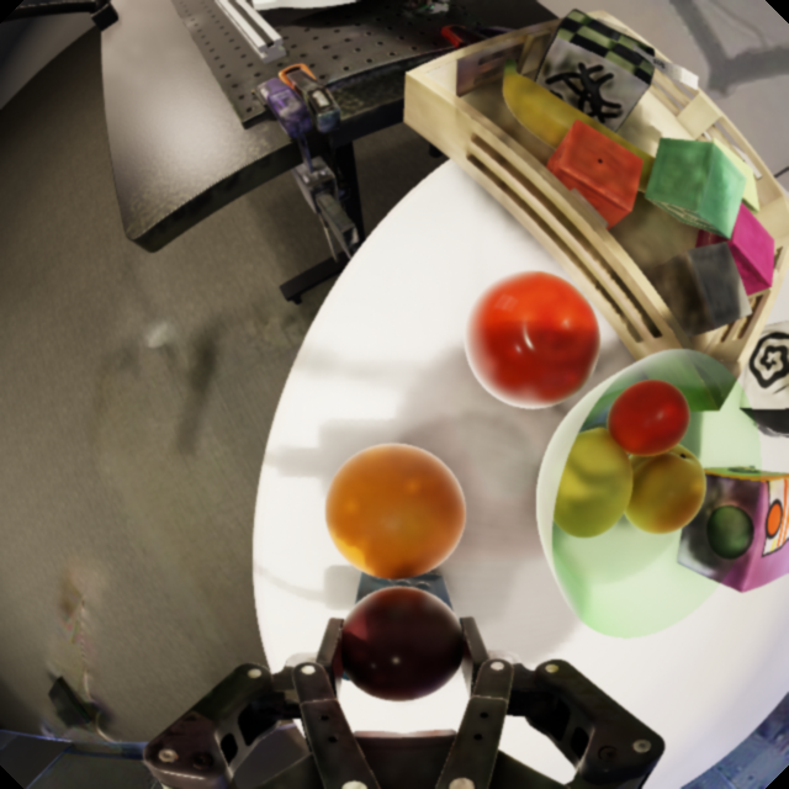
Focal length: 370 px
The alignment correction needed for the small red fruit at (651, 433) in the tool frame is 128 millimeters right and 91 millimeters up.
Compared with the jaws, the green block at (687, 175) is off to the right.
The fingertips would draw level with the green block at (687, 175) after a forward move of 6 millimeters.
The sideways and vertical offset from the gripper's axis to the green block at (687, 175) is 196 millimeters right and 260 millimeters up.
